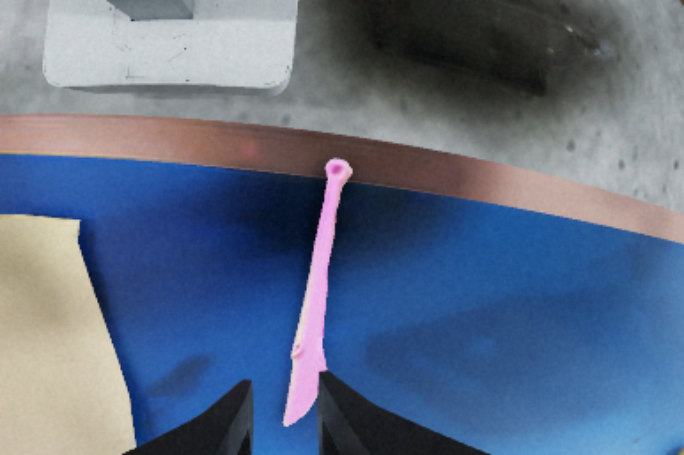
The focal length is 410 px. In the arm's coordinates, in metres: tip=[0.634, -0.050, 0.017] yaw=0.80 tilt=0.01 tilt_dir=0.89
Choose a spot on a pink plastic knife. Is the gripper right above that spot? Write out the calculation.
Pink plastic knife: pixel (339, 176)
Where the gripper would land: (283, 329)
Error right in the image ≈ 0.018 m
Error up in the image ≈ 0.056 m
Image right, in the arm's axes = (cos(yaw), sin(yaw)) = (cos(0.80), sin(0.80)) = (0.697, 0.717)
Image up, in the arm's axes = (-sin(yaw), cos(yaw)) = (-0.717, 0.697)
Move = error right · image right + error up · image up = 0.018 · (0.697, 0.717) + 0.056 · (-0.717, 0.697) = (-0.028, 0.052) m
Target = tip + move = (0.634, -0.050) + (-0.028, 0.052) = (0.606, 0.002) m
Length of the move = √((-0.028)² + 0.052²) = 0.059 m
Lined up (within 0.02 m)? 0.059 ≥ 0.02, so no
